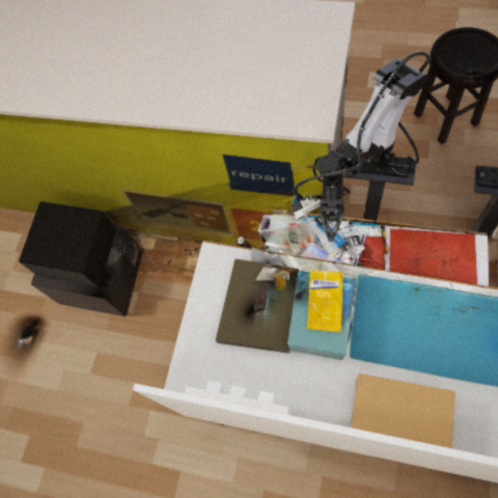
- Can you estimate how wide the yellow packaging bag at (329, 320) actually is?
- Roughly 0.3 feet.
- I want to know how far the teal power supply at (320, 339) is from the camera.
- Roughly 4.6 feet.
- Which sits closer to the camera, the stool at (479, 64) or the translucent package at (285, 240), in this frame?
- The translucent package.
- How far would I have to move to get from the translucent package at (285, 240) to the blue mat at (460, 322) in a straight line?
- Roughly 1.8 feet.
